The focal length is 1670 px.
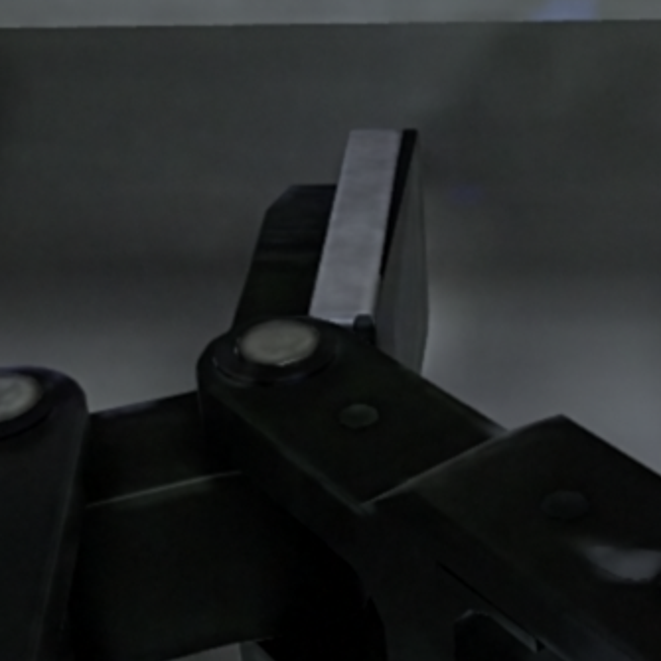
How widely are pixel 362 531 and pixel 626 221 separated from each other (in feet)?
0.595

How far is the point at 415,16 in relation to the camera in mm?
126

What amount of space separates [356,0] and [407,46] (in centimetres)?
14.1

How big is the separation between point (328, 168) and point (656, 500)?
18.7 cm

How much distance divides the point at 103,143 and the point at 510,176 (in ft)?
0.221

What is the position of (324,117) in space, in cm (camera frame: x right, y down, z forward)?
(-0.1, -3.5, 27.0)

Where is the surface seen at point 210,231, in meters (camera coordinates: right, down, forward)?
(-0.020, -0.017, 0.284)

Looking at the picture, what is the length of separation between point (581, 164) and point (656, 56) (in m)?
0.022

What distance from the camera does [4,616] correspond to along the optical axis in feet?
0.313

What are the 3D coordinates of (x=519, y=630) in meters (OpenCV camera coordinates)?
(0.010, 0.016, 0.091)

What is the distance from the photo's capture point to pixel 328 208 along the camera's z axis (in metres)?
0.148

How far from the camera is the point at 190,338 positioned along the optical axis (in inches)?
11.62

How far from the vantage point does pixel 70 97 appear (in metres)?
0.273

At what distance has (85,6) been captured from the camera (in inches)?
4.98

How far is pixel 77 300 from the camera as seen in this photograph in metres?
0.294

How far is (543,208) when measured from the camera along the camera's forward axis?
0.902 feet

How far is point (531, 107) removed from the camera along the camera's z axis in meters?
0.266
